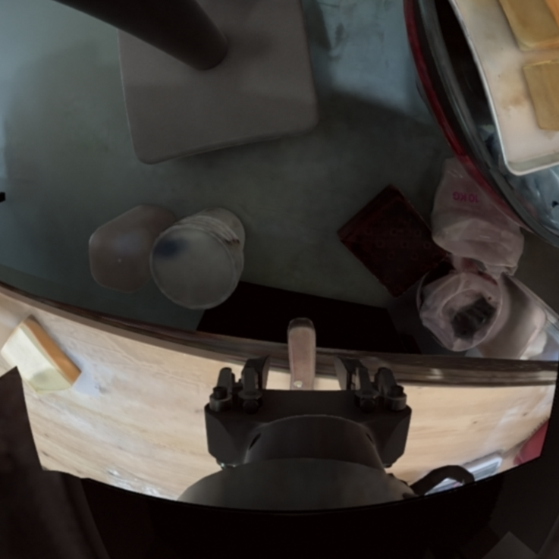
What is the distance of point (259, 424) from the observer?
0.345 ft

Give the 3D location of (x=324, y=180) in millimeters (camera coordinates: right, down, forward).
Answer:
(162, -363, 1029)

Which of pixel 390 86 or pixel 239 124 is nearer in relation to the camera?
pixel 239 124

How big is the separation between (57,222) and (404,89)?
1.63 metres

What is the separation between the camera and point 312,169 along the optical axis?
1014 millimetres

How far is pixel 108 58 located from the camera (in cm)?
81.6

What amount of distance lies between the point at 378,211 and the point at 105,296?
133.0 cm

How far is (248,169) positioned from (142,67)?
526mm

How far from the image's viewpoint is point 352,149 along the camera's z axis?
968mm

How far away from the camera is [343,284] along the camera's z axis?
48.06 inches

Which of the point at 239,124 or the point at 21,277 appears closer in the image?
the point at 239,124

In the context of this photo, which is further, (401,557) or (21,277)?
(21,277)

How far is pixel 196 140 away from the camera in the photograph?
753 millimetres

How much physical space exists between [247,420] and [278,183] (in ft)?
3.35

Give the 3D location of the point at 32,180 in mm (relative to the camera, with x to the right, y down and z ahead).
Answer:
(-1247, -475, 1057)

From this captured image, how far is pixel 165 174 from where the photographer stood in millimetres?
1044

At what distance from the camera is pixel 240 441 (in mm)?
102

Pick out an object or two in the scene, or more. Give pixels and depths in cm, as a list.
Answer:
- dark red box [396,251]: 106.9 cm
- pale cream slice [39,359]: 25.7 cm
- bin bag [457,325]: 106.2 cm
- long knife [301,348]: 23.3 cm
